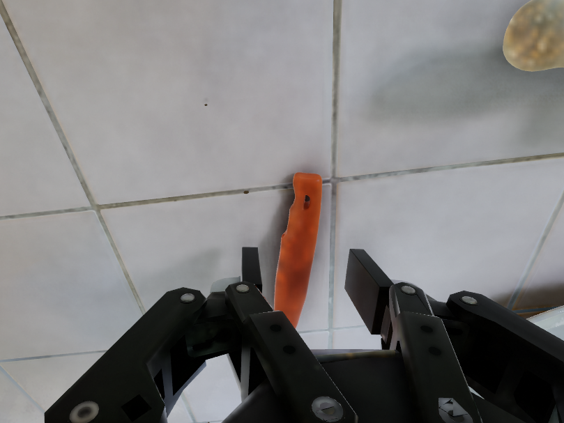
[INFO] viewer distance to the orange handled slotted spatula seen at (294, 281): 0.18 m
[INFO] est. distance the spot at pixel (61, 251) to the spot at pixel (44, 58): 0.10 m
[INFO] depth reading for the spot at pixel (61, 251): 0.17 m
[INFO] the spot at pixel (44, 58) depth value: 0.12 m
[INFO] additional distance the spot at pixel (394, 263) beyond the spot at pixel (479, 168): 0.03 m
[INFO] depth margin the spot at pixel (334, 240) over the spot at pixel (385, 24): 0.06 m
